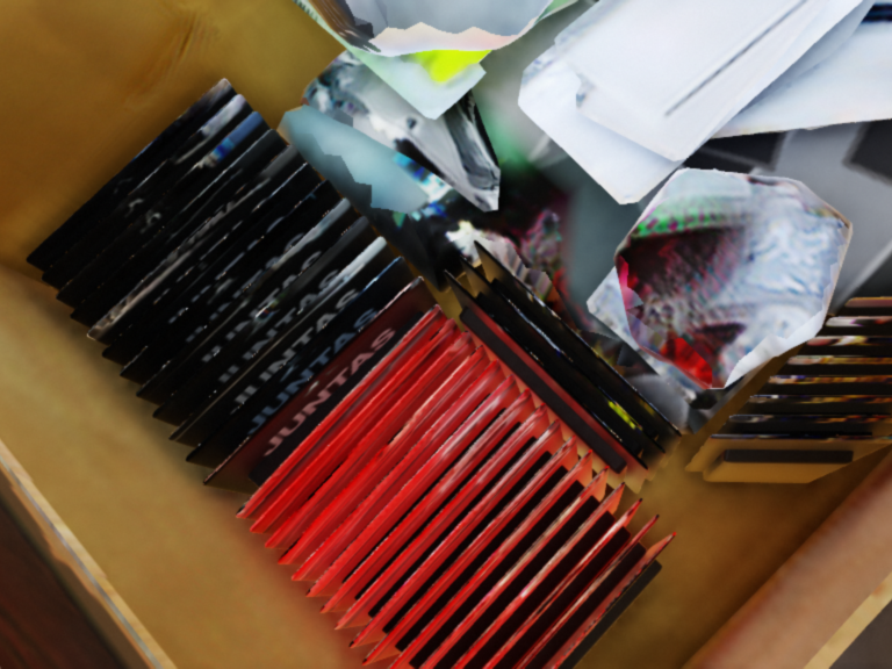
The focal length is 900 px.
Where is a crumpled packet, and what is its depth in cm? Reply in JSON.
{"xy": [763, 249], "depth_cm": 35.1}
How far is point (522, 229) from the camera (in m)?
0.474
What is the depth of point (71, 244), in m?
0.485
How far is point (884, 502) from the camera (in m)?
0.346
